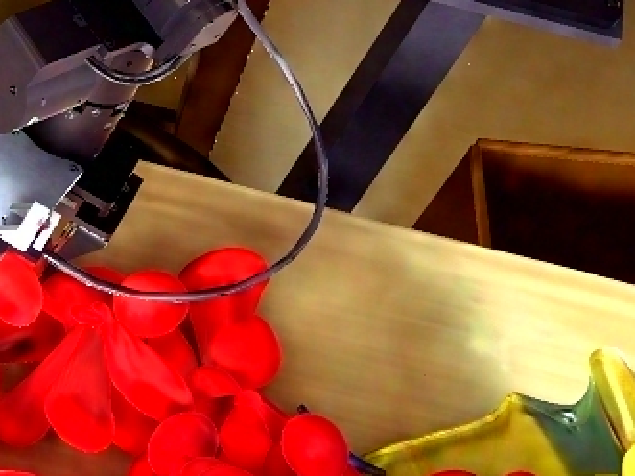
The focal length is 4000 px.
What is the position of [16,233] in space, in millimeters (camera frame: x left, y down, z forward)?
(173, -3, 2307)

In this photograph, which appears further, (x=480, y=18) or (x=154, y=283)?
(x=480, y=18)

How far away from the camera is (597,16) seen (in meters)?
2.689

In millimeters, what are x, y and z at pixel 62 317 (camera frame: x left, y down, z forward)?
(156, 49, 2442)

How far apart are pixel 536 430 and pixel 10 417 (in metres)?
0.341

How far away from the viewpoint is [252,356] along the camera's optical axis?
2.462 meters

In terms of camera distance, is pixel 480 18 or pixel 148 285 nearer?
pixel 148 285

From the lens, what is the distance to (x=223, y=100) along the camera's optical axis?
3.212 m

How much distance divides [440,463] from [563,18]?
356mm

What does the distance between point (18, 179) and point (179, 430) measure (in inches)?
7.01

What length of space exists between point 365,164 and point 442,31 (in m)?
0.186

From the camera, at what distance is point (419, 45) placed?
2759mm

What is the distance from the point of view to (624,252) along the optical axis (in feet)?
10.316

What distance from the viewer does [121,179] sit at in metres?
2.381

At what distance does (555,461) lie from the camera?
98.71 inches

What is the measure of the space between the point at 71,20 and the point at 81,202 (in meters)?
0.145

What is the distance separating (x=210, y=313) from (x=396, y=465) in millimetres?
151

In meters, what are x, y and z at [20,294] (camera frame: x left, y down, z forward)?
(0.180, 0.034, 2.421)

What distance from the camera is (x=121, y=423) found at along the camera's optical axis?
2424 mm

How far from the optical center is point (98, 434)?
239.2 cm
